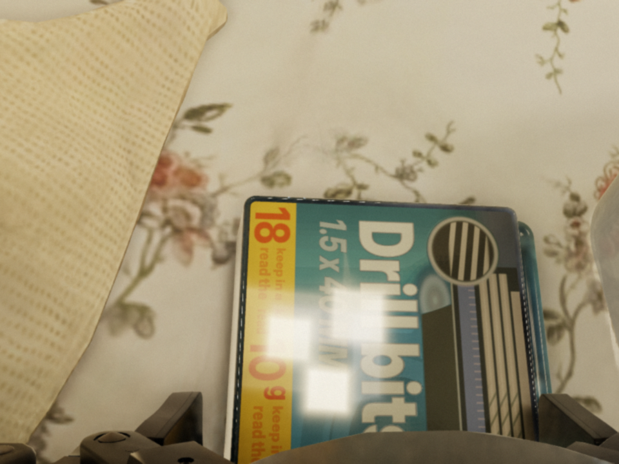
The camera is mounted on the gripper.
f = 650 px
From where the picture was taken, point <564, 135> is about 235 millimeters away.
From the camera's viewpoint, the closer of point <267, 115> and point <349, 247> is point <349, 247>.
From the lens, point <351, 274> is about 177 millimeters away.
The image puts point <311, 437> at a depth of 162 millimeters.
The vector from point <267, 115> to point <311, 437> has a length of 111 millimeters.
